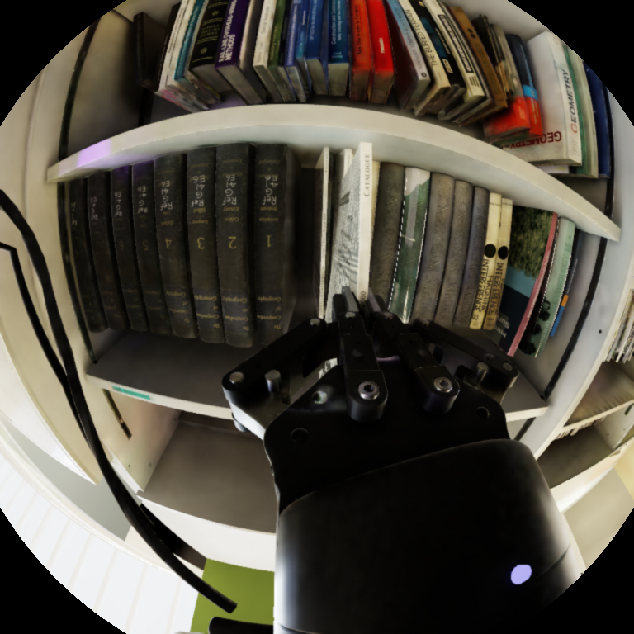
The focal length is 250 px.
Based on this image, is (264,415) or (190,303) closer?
(264,415)

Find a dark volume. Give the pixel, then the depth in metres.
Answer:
(87, 267), 0.312 metres

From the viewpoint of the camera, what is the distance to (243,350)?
19.11 inches

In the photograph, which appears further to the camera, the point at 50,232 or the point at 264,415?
the point at 50,232

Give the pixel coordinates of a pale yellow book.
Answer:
(496, 206)

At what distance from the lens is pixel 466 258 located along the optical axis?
37.3cm

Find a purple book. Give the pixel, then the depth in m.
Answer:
(234, 44), 0.205 m

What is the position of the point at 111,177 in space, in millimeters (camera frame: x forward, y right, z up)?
(268, -325, 221)

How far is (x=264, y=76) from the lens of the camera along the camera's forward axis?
0.904 feet

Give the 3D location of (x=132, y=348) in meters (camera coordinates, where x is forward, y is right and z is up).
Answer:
(0.439, -0.390, -0.067)

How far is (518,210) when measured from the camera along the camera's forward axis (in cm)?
35.3

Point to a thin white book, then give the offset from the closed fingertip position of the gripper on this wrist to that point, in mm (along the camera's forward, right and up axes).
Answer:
(358, 243), offset (-36, -2, 28)

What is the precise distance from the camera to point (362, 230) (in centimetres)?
12.9

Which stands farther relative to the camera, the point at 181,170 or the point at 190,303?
the point at 190,303

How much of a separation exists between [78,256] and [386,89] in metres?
0.62

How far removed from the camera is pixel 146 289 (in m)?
0.35

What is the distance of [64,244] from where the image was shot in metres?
0.28

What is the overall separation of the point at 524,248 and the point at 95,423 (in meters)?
0.92

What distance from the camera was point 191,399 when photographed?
349 mm

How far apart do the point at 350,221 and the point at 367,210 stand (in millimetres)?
36

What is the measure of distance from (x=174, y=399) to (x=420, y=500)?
0.41 meters
